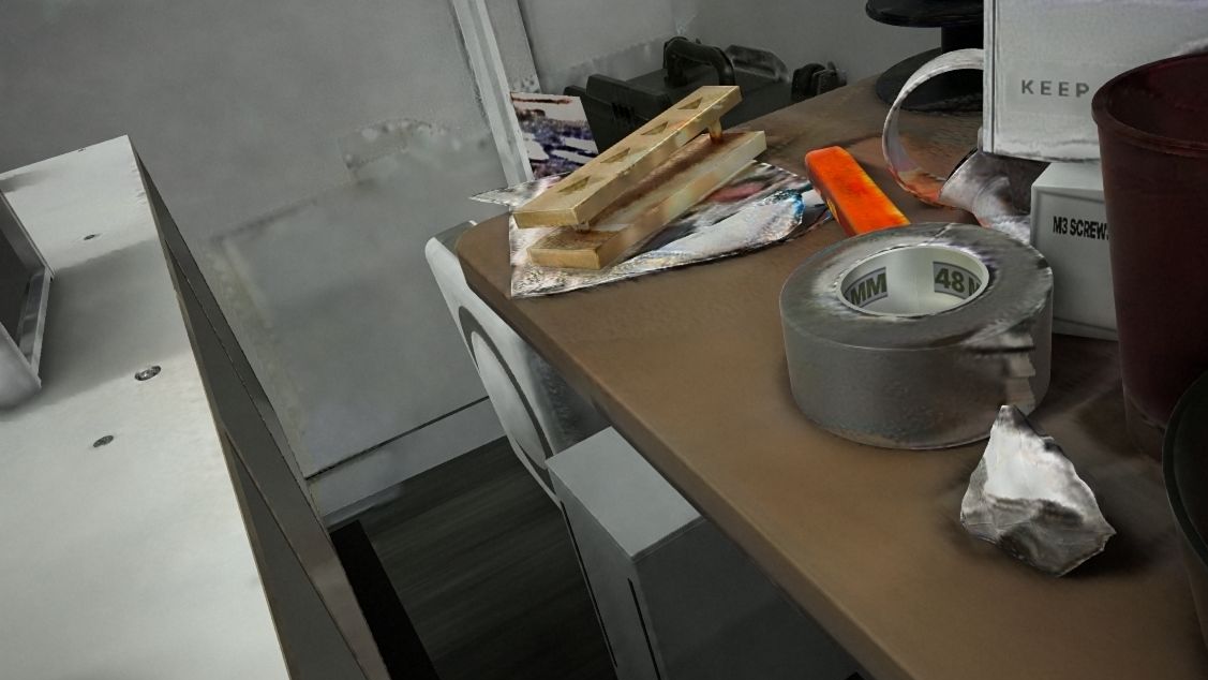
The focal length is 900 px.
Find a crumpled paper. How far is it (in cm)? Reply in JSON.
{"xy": [1024, 496], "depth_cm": 29.5}
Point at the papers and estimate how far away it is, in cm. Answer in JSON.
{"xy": [711, 230], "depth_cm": 56.4}
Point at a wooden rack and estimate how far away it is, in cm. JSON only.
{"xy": [596, 211], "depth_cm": 55.3}
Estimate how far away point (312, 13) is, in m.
1.411
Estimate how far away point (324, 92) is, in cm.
146.6
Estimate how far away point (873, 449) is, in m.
0.372
